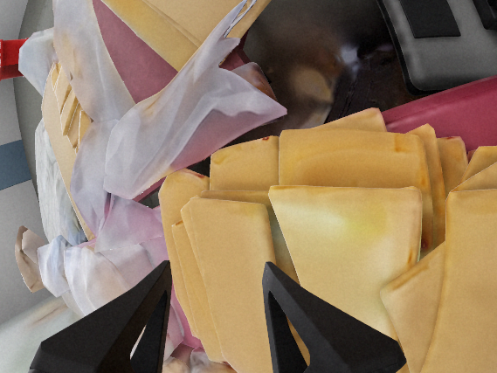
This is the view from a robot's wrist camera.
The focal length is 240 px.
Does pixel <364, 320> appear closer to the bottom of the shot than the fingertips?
yes
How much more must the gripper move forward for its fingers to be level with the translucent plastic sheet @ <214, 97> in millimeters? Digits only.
215
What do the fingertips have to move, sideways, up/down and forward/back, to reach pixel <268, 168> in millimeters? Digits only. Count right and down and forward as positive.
(55, -4, 149)
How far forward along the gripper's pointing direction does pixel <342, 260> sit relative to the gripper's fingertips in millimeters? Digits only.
48
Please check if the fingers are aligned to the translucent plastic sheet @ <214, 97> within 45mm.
no
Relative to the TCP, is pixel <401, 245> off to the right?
yes
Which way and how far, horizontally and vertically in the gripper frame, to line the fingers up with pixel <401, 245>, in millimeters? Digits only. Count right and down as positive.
(142, 13)
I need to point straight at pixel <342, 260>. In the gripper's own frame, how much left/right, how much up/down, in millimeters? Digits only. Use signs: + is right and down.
(105, 42)
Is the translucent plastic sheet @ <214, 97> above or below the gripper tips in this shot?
above
